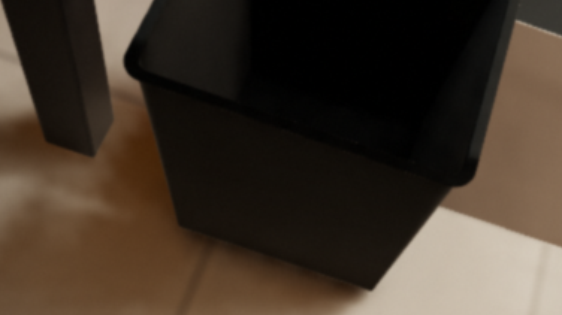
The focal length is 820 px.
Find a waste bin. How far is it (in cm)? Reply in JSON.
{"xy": [302, 144], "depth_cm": 54.7}
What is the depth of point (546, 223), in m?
0.838
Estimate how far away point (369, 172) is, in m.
0.556
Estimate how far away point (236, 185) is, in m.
0.638
